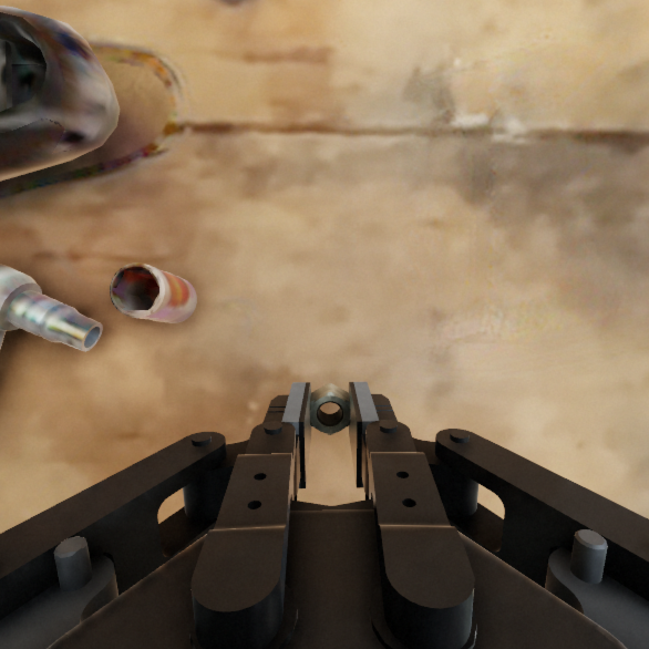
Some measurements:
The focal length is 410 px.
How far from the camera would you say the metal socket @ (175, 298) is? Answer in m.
0.170

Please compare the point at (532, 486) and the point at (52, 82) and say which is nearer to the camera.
point at (532, 486)

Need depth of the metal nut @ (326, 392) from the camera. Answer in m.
0.148

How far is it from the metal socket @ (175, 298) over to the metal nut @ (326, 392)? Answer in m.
0.074

